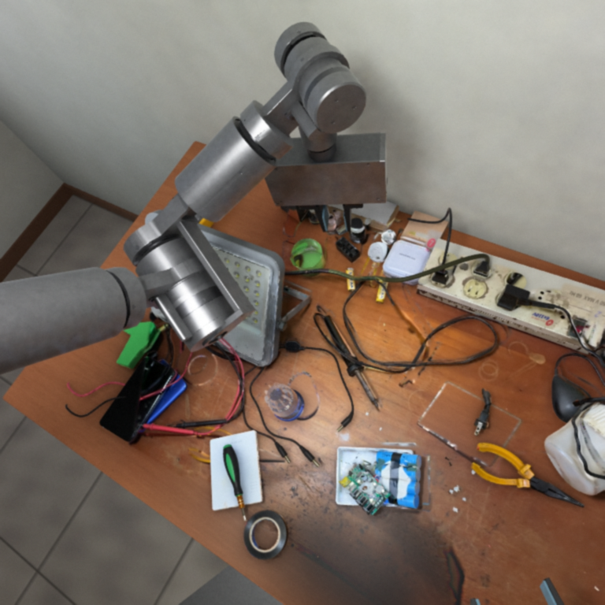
Camera distance of the black cable at pixel column 430, row 335? Answer in a sentence.
=> It's 0.794 metres away.
Report the depth difference of the black phone at pixel column 154, row 384 with respect to the blue battery pack at pixel column 389, row 468. Answer in a sentence.
=> It's 0.138 metres deeper.
Estimate depth: the surface at column 166, row 349. Tell me briefly.
=> 0.883 metres.
The clear plastic cap at pixel column 283, row 401 is how far from the camera? Answer in a sentence.
=> It's 0.716 metres away.
Please report the distance between the lens and the surface at column 46, row 536. Tell me briefly.
=> Somewhere near 1.531 metres.
i need the depth for the surface at column 124, row 405
Tell me briefly.
=> Close to 0.830 metres.
